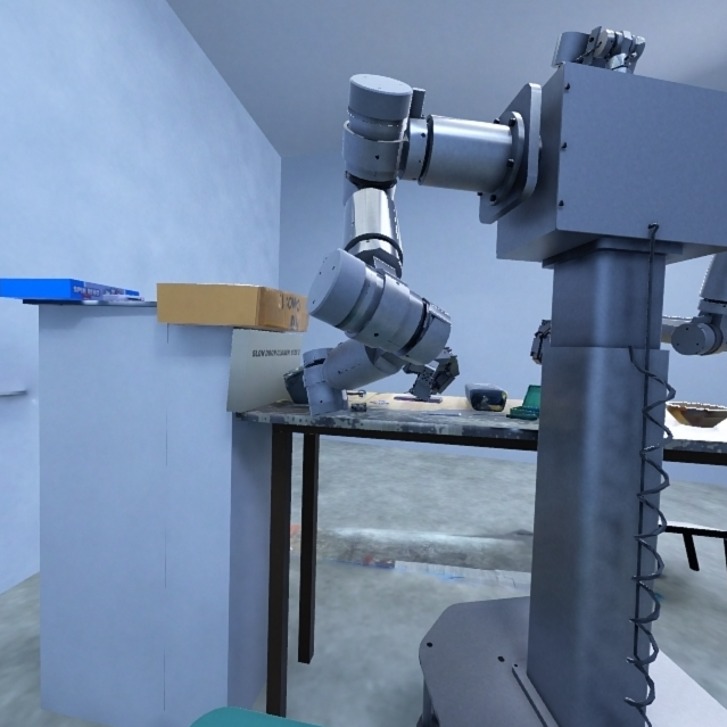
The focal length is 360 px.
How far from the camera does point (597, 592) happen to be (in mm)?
534

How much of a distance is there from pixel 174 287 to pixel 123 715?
1.129 meters

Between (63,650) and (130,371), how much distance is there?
793 millimetres

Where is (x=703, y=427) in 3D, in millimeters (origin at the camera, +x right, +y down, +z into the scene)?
(763, 142, 759)

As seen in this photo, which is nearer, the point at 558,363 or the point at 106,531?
the point at 558,363

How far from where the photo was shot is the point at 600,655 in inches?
21.26

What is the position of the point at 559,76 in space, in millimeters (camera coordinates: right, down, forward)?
(271, -394, 478)

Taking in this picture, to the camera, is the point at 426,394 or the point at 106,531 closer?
the point at 426,394

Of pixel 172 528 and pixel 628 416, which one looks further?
pixel 172 528

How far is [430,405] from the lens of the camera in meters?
0.987

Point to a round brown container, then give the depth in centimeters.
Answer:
[697, 414], 74.6 centimeters

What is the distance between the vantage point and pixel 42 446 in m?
1.029

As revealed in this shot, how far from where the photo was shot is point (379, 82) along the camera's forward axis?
0.476 m

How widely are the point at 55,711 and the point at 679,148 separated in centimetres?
189.7

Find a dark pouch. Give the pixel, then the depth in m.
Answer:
(484,402), 0.916 m

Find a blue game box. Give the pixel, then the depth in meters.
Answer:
[17, 291], 0.947 meters

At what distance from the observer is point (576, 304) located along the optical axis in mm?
567

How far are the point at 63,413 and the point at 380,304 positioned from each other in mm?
1053

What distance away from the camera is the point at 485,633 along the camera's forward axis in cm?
78.6

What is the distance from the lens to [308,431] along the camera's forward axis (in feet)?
3.052
